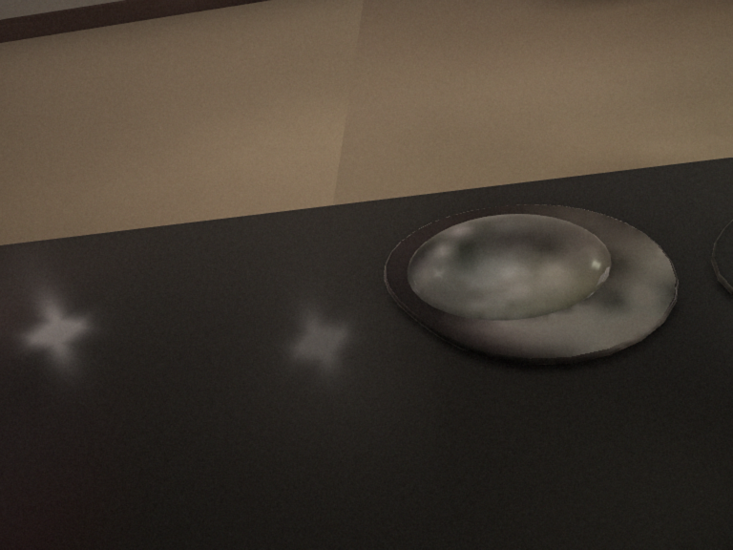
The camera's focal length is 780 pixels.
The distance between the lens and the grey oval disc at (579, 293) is 18 cm.
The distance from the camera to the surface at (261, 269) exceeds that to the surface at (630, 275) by 3 cm.
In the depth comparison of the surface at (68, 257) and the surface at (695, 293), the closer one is the surface at (695, 293).
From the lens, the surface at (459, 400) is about 16 cm away.
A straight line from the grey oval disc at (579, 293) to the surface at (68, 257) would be 15 cm long.
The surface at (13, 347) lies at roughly 20 cm from the camera.
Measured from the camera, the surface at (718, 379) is 15 cm away.
